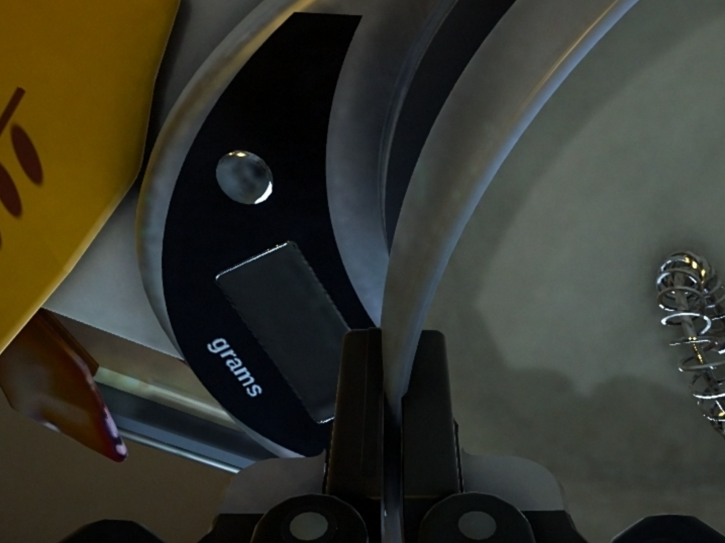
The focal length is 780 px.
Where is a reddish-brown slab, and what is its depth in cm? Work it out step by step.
Position in the image: (74, 402)
Endpoints: (39, 422), (97, 369)
Size in the image = √((97 - 39)² + (422 - 369)²) = 79 px
Actual size ≈ 8.1 cm
Distance = focal length × actual size / size in the image = 780 × 8.1 / 79 = 80.0 cm
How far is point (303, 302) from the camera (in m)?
0.20
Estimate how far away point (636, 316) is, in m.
0.18
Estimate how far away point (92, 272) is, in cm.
21.3
